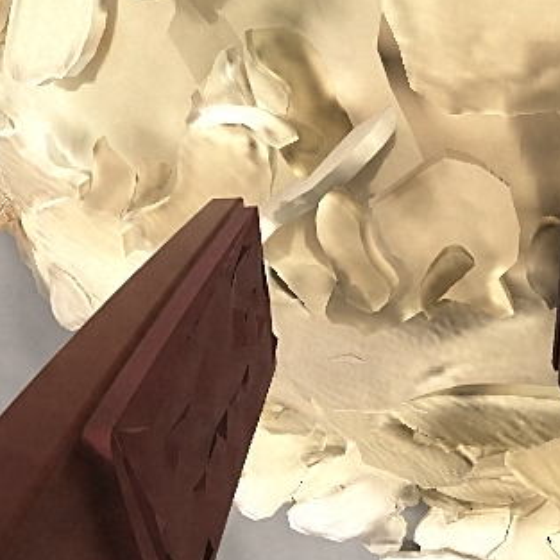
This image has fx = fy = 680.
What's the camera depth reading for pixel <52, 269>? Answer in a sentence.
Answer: The camera sees pixel <52, 269> at a depth of 0.148 m.
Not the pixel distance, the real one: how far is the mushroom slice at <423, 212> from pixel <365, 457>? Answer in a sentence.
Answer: distance from the mushroom slice at <423, 212> to pixel <365, 457> is roughly 0.085 m
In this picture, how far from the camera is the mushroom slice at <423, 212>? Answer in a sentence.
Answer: Relative to the camera, the mushroom slice at <423, 212> sits at a depth of 0.081 m.
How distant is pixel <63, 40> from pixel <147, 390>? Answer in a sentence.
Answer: From pixel <147, 390> to pixel <63, 40> it is 0.074 m.
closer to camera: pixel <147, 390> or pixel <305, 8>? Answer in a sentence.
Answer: Between pixel <147, 390> and pixel <305, 8>, the one that comes first in depth is pixel <147, 390>.
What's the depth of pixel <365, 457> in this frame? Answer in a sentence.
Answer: The distance from the camera to pixel <365, 457> is 0.151 m.
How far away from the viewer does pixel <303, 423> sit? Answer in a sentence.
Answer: The camera is separated from pixel <303, 423> by 0.168 m.
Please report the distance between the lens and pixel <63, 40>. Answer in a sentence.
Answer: Looking through the camera, pixel <63, 40> is about 0.097 m away.
